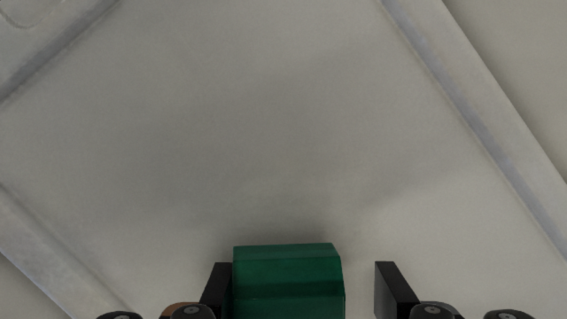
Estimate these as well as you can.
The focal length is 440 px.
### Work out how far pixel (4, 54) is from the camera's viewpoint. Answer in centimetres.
15.6 centimetres or so.

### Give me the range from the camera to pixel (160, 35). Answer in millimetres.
Estimated at 166 millimetres.

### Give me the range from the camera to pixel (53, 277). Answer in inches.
Close to 6.8 inches.

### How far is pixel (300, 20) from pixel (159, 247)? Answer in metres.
Approximately 0.108 metres.

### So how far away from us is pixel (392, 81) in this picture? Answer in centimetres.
Looks like 17.9 centimetres.

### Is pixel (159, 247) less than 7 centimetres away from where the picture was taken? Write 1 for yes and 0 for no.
0

